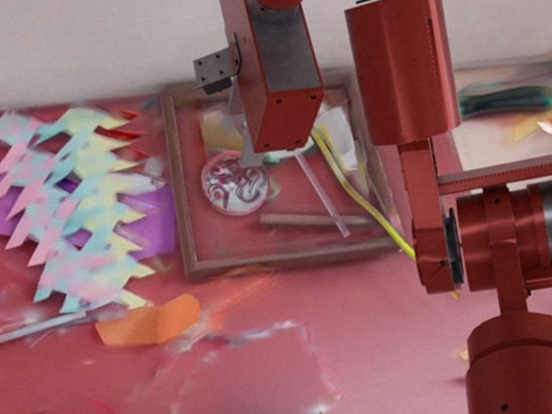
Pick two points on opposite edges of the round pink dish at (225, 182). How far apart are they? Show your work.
Physical span ~ 7.5 cm
Opposite edges: (204, 166), (263, 200)
Span in the image = sqrt((263 - 204)**2 + (200 - 166)**2) = 68 px
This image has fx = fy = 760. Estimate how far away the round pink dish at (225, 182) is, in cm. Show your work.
Depth = focal length * physical span / span in the image = 760 * 7.5 / 68 = 83.8 cm
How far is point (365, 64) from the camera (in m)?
0.480
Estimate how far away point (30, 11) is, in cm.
71.7
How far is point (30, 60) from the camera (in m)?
0.782
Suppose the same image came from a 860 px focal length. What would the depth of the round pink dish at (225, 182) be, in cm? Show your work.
Depth = focal length * physical span / span in the image = 860 * 7.5 / 68 = 94.9 cm
